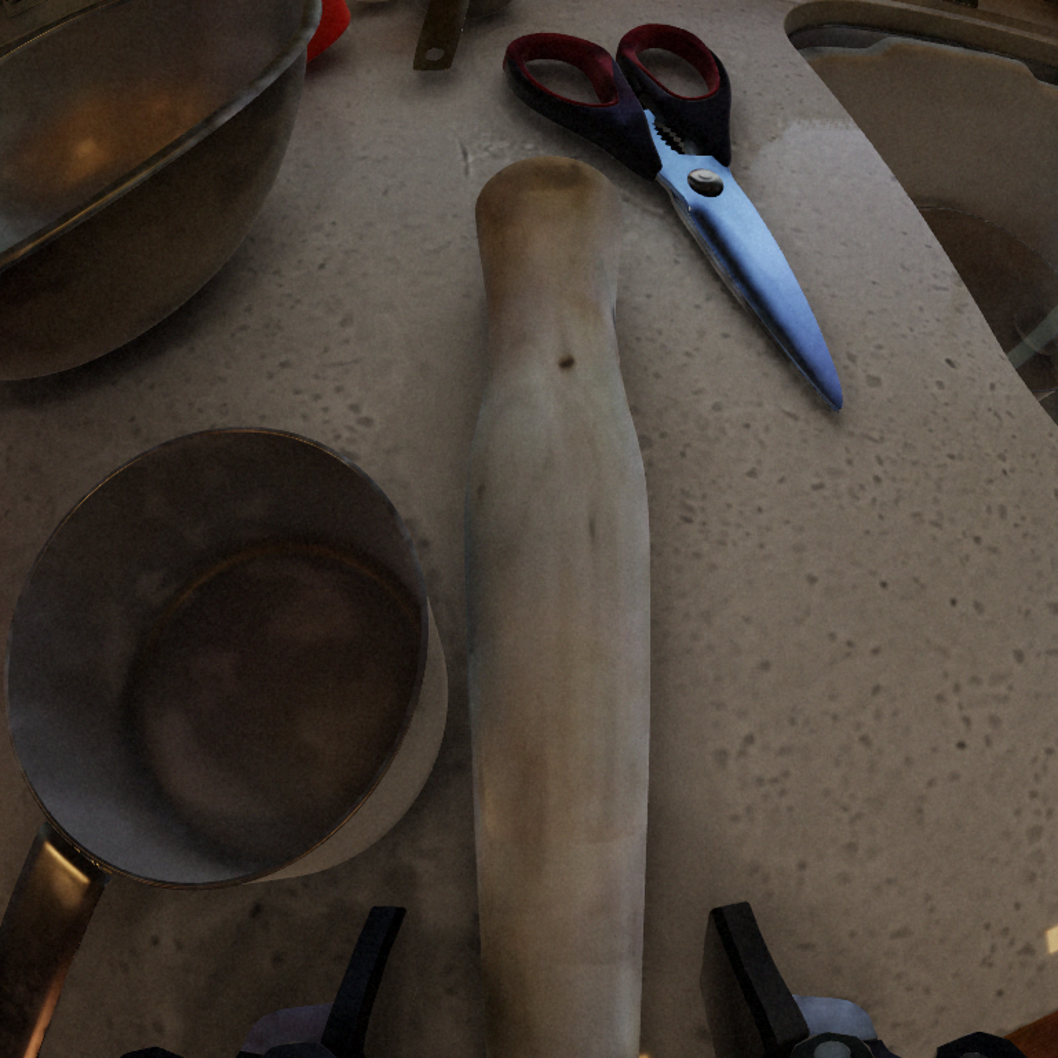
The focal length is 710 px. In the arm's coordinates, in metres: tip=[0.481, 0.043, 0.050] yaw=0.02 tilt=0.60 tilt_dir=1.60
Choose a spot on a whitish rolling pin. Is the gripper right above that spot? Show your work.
Whitish rolling pin: at (551, 507)
Going straight down, the gripper lands at: (558, 933)
Gap right in the picture ≈ 0.000 m
Gap up in the picture ≈ 0.076 m
Picture right, in the arm's axes = (cos(yaw), sin(yaw)) = (cos(0.02), sin(0.02)) = (1.000, 0.020)
Picture up, in the arm's axes = (-sin(yaw), cos(yaw)) = (-0.020, 1.000)
Move = gap right × picture right + gap up × picture up = 0.000 × (1.000, 0.020) + 0.076 × (-0.020, 1.000) = (-0.002, 0.076) m
Goal = tip + move = (0.481, 0.043) + (-0.002, 0.076) = (0.479, 0.119) m
Distance to move = √((-0.002)² + 0.076²) = 0.076 m
Lined up (within 0.02 m)? 0.076 ≥ 0.02, so no
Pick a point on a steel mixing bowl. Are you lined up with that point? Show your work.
Steel mixing bowl: at (130, 120)
Going straight down, the gripper lands at: (558, 933)
Gap right in the picture ≈ -0.182 m
Gap up in the picture ≈ 0.280 m
Picture right, in the arm's axes = (cos(yaw), sin(yaw)) = (cos(0.02), sin(0.02)) = (1.000, 0.020)
Picture up, in the arm's axes = (-sin(yaw), cos(yaw)) = (-0.020, 1.000)
Move = gap right × picture right + gap up × picture up = -0.182 × (1.000, 0.020) + 0.280 × (-0.020, 1.000) = (-0.188, 0.276) m
Goal = tip + move = (0.481, 0.043) + (-0.188, 0.276) = (0.293, 0.319) m
Distance to move = √((-0.188)² + 0.276²) = 0.334 m
Lined up (within 0.02 m)? 0.334 ≥ 0.02, so no
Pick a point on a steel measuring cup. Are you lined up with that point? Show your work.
Steel measuring cup: at (159, 615)
Going straight down, the gripper lands at: (558, 933)
Gap right in the picture ≈ -0.098 m
Gap up in the picture ≈ 0.067 m
Picture right, in the arm's axes = (cos(yaw), sin(yaw)) = (cos(0.02), sin(0.02)) = (1.000, 0.020)
Picture up, in the arm's axes = (-sin(yaw), cos(yaw)) = (-0.020, 1.000)
Move = gap right × picture right + gap up × picture up = -0.098 × (1.000, 0.020) + 0.067 × (-0.020, 1.000) = (-0.099, 0.065) m
Goal = tip + move = (0.481, 0.043) + (-0.099, 0.065) = (0.382, 0.108) m
Distance to move = √((-0.099)² + 0.065²) = 0.118 m
Lined up (within 0.02 m)? 0.118 ≥ 0.02, so no
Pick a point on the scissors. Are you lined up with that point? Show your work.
Scissors: at (703, 192)
Going straight down, the gripper lands at: (558, 933)
Gap right in the picture ≈ 0.050 m
Gap up in the picture ≈ 0.212 m
Picture right, in the arm's axes = (cos(yaw), sin(yaw)) = (cos(0.02), sin(0.02)) = (1.000, 0.020)
Picture up, in the arm's axes = (-sin(yaw), cos(yaw)) = (-0.020, 1.000)
Move = gap right × picture right + gap up × picture up = 0.050 × (1.000, 0.020) + 0.212 × (-0.020, 1.000) = (0.046, 0.213) m
Goal = tip + move = (0.481, 0.043) + (0.046, 0.213) = (0.527, 0.256) m
Distance to move = √(0.046² + 0.213²) = 0.218 m
Lined up (within 0.02 m)? 0.218 ≥ 0.02, so no
